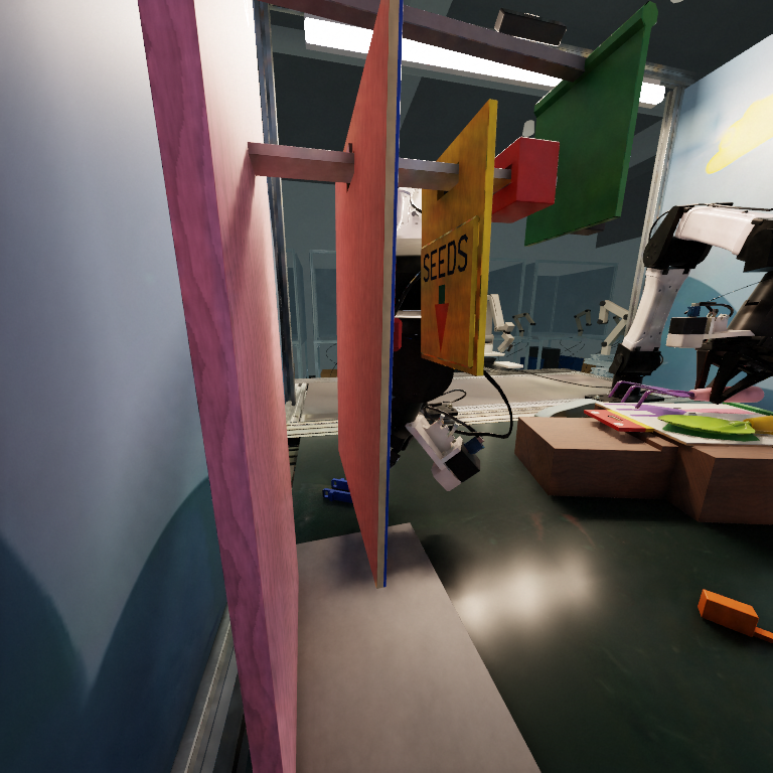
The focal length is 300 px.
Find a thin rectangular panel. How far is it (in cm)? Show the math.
Location: (362, 216)
Opposite edges: (366, 553), (369, 44)
Size in the image = sqrt((369 - 366)**2 + (553 - 44)**2) = 509 px
Actual size ~ 18.9 cm
Depth = focal length * actual size / size in the image = 300 * 18.9 / 509 = 11.1 cm
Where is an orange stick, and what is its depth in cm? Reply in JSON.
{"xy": [719, 605], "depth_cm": 23.3}
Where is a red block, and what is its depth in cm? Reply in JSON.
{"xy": [531, 160], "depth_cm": 14.4}
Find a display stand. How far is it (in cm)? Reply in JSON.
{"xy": [312, 660], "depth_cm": 19.9}
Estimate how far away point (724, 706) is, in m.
0.19
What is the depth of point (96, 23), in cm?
15.4
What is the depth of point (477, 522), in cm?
35.4
